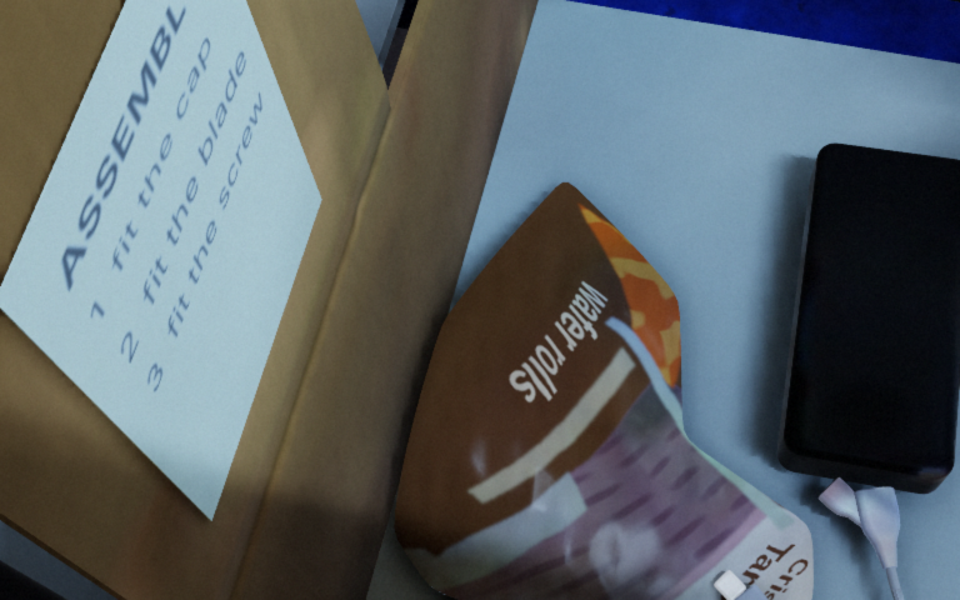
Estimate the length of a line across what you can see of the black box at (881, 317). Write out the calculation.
True size ≈ 16.2 cm
Endpoints: (857, 524), (902, 152)
Apparent size = √((902 - 857)² + (524 - 152)²) = 375 px
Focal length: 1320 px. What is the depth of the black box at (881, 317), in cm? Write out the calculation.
Depth = focal length × true size / apparent size = 1320 × 16.2 / 375 = 57.0 cm
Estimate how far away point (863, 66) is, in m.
0.630
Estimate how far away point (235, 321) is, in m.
0.334
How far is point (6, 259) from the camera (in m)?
0.225
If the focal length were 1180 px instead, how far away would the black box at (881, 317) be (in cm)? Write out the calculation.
Depth = focal length × true size / apparent size = 1180 × 16.2 / 375 = 51.0 cm
